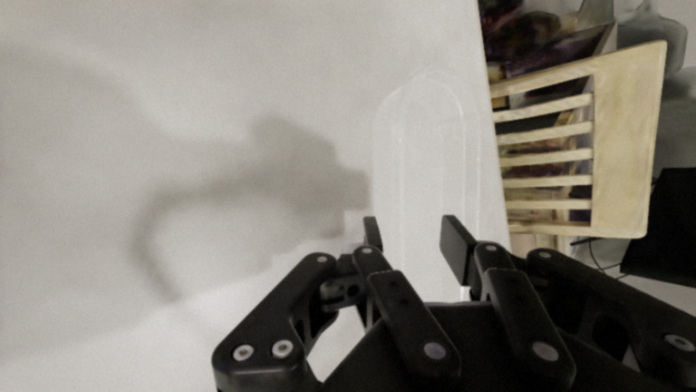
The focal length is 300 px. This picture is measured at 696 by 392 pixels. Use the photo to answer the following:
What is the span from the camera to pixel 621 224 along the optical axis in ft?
2.254

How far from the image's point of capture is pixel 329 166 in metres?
0.171

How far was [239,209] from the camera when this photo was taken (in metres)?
0.135

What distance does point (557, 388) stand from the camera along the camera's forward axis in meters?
0.066

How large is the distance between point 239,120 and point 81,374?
4.16 inches

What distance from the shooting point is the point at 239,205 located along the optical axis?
134 millimetres

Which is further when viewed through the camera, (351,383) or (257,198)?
(257,198)

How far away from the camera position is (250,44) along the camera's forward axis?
0.133m

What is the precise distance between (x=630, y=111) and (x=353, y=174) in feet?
2.291

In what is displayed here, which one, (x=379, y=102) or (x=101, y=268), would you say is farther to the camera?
(x=379, y=102)

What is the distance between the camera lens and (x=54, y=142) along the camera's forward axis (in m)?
0.091

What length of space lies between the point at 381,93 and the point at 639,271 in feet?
2.608

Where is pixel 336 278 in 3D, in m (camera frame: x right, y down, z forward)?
(-0.004, 0.032, 0.117)

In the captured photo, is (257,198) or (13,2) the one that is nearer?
(13,2)

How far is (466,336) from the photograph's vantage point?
0.083 meters

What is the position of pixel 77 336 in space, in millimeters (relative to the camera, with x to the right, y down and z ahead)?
(-88, 46, 98)

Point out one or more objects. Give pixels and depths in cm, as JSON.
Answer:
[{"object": "chair", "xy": [622, 210], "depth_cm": 67.7}]

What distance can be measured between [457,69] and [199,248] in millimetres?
261
